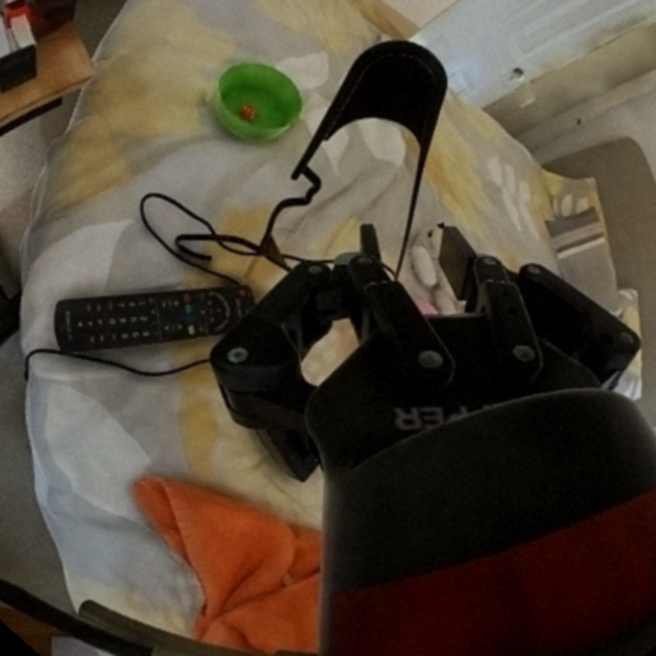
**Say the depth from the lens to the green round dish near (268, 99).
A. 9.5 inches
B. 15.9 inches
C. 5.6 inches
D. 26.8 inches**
B. 15.9 inches

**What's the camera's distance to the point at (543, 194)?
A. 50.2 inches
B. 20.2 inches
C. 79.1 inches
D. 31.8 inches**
A. 50.2 inches

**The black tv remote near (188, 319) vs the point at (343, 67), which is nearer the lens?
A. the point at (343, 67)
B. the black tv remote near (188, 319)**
B. the black tv remote near (188, 319)

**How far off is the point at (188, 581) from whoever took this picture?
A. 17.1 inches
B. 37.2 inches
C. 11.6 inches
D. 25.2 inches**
C. 11.6 inches

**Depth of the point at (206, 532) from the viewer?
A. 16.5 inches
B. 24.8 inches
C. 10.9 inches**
C. 10.9 inches

